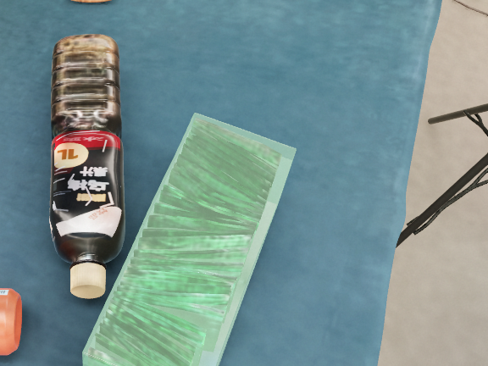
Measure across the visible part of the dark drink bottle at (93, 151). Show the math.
Real size ≈ 6.6 cm
Endpoints: (50, 152), (123, 151)
Size in the image = √((123 − 50)² + (152 − 151)²) = 73 px
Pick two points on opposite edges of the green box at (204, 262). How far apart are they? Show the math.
Real size ≈ 9.6 cm
Endpoints: (135, 237), (249, 279)
Size in the image = √((249 − 135)² + (279 − 237)²) = 121 px
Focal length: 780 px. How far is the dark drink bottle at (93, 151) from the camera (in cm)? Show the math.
Depth = focal length × real size ÷ size in the image = 780 × 6.6 ÷ 73 = 70.5 cm
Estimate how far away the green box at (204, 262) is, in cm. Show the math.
Depth = focal length × real size ÷ size in the image = 780 × 9.6 ÷ 121 = 61.9 cm
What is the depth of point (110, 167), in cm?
69.6
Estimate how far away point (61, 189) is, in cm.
68.1
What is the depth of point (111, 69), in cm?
75.8
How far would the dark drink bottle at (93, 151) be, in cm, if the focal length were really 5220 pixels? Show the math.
Depth = focal length × real size ÷ size in the image = 5220 × 6.6 ÷ 73 = 471.9 cm
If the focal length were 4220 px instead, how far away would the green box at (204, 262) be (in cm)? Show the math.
Depth = focal length × real size ÷ size in the image = 4220 × 9.6 ÷ 121 = 334.8 cm
